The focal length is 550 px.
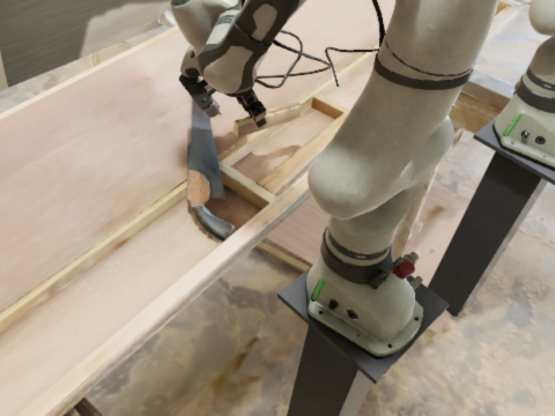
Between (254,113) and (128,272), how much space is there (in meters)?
0.400

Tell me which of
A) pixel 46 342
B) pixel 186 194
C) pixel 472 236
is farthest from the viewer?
pixel 472 236

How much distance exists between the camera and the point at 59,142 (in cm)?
125.4

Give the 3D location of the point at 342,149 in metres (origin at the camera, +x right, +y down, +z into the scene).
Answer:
(0.085, -0.076, 0.726)

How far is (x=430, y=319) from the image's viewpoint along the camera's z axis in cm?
103.7

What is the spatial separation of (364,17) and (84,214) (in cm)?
109.1

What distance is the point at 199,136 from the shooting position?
127.2cm

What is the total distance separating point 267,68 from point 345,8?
43.4 centimetres

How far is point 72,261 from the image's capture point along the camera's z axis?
1040 mm

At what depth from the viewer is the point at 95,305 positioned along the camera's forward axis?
1.026 meters

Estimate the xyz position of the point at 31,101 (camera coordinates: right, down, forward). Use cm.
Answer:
(-60.8, -26.4, 135.1)

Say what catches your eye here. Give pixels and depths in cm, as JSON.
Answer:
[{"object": "hand saw", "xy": [206, 169], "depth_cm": 122.2}]

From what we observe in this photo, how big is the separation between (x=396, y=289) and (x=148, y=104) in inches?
30.57

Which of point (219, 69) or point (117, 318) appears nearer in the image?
point (219, 69)

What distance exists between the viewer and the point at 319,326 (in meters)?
1.007

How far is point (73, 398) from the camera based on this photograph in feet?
2.912

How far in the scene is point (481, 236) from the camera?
5.354 feet

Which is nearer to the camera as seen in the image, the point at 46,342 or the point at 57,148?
the point at 46,342
